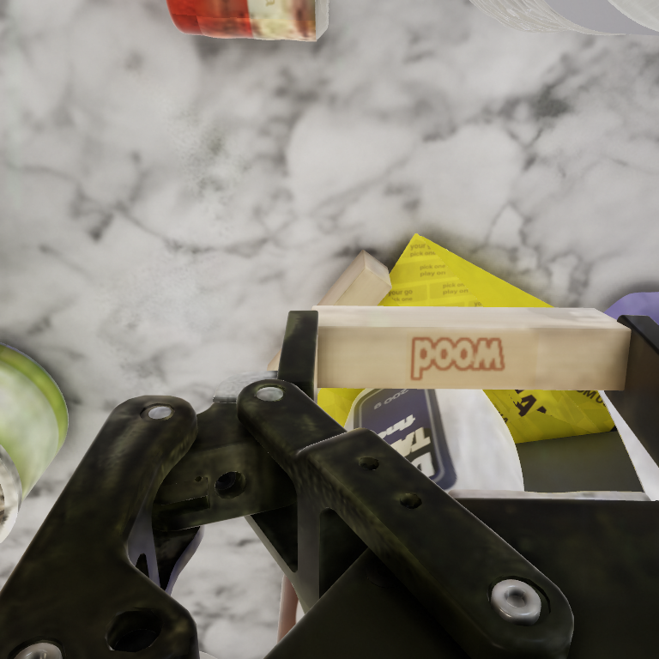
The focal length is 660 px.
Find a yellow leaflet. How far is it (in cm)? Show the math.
Position in the image: (489, 292)
Opposite edges: (474, 296), (487, 272)
Span in pixels = √((487 − 474)² + (296 − 272)²) = 27 px
Physical span ≈ 1.3 cm
Depth = focal length × physical span / span in pixels = 660 × 1.3 / 27 = 31.8 cm
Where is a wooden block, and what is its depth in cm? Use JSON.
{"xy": [389, 349], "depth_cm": 15.1}
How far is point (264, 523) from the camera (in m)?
0.118
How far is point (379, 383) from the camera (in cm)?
15.3
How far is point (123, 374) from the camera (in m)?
0.325
